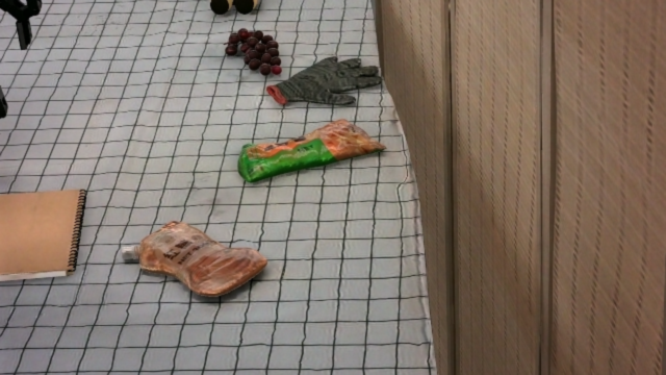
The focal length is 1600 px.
Question: I need to know if pixel 664,331 is closer than 70 centimeters to the camera.
Answer: no

Question: Looking at this photo, what's the depth of the grey knitted glove @ 324,92? No need to be exact. Reply in plain English.
Answer: The estimated depth of the grey knitted glove @ 324,92 from the camera is 245 centimeters.

Question: Is pixel 474,276 nearer to the camera than pixel 361,359, or the other way round? Reply in plain English.
Answer: Out of pixel 361,359 and pixel 474,276, closest to the camera is pixel 361,359.

Question: i need the depth for the brown spouted pouch @ 187,245
No need to be exact. Reply in plain English.
Answer: The brown spouted pouch @ 187,245 lies at roughly 208 centimeters from the camera.

Question: Work out how far pixel 319,174 is from the camera's viewpoint. No need to be exact. Reply in plain English.
Answer: Along the camera's viewing axis, pixel 319,174 is 226 centimeters out.

Question: Give me the direct distance from pixel 84,74 to the grey knitted glove @ 324,92. No need to be exact. Reply in plain English.
Answer: Straight-line distance, pixel 84,74 to the grey knitted glove @ 324,92: 41 centimeters.

